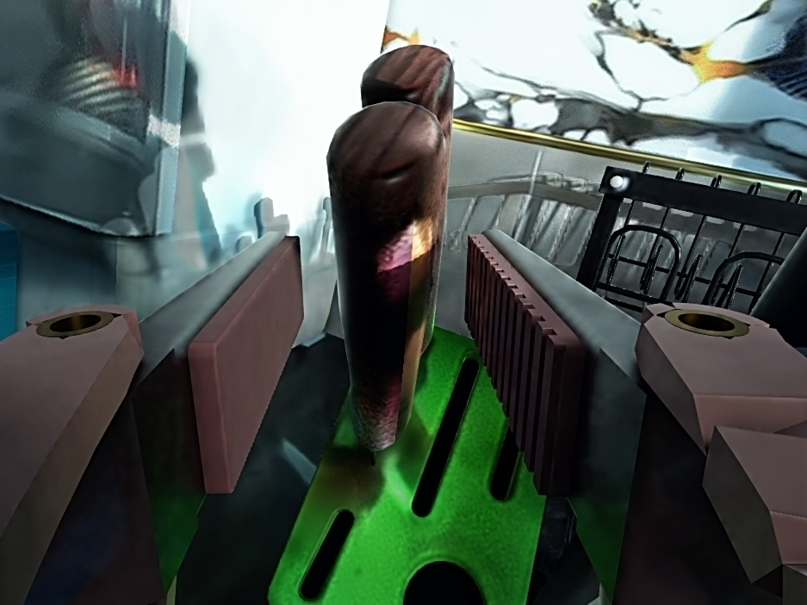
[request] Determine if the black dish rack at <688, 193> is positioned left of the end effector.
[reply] no
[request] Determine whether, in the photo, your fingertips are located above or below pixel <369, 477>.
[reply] above
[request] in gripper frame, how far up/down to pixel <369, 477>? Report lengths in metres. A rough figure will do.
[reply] 0.08 down
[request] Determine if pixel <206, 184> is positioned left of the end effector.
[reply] yes
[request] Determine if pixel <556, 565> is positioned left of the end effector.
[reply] no
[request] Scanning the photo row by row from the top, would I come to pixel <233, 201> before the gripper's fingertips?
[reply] yes
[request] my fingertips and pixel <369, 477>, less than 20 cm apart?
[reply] yes
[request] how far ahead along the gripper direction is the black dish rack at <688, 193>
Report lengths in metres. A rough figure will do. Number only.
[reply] 0.14
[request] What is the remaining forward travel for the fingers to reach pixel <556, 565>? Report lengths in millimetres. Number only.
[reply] 79
